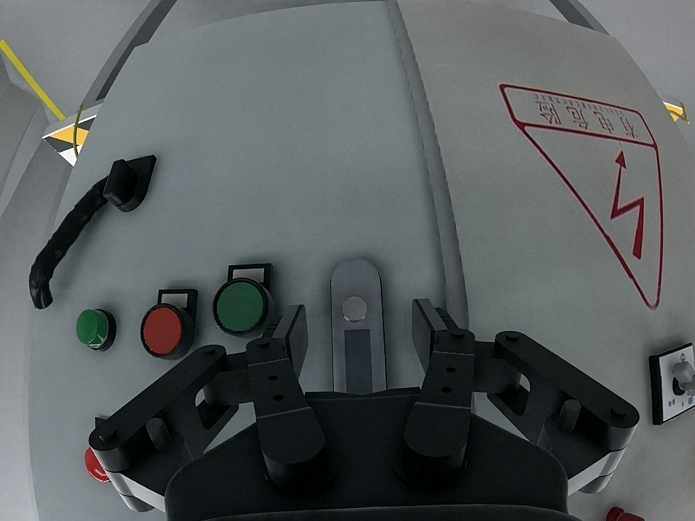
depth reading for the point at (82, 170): 8.9in
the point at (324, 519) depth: 0.9in
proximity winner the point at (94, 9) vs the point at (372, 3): The point at (372, 3)
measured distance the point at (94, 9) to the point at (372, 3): 51.7in
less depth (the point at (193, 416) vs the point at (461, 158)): The point at (193, 416)
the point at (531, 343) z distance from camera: 3.8in
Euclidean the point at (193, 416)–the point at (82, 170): 10.6in
